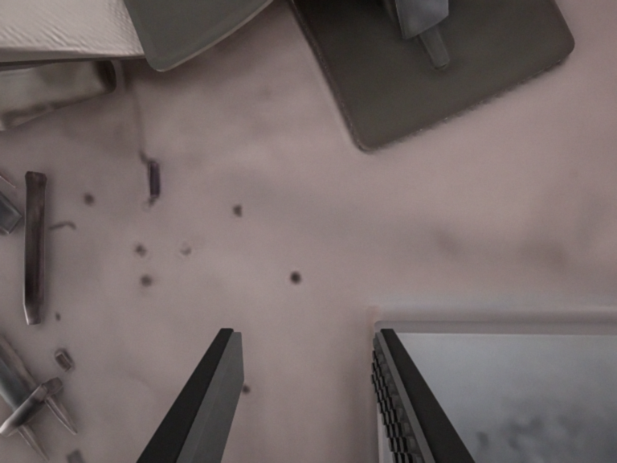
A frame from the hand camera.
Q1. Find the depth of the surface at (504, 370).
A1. Estimated at 133 mm.

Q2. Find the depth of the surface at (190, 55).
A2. Estimated at 122 mm.

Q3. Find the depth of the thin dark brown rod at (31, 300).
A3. Estimated at 176 mm.

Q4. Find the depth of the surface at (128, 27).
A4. Estimated at 136 mm.

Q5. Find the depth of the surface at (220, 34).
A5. Estimated at 119 mm.

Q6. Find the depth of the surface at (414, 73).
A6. Estimated at 159 mm.

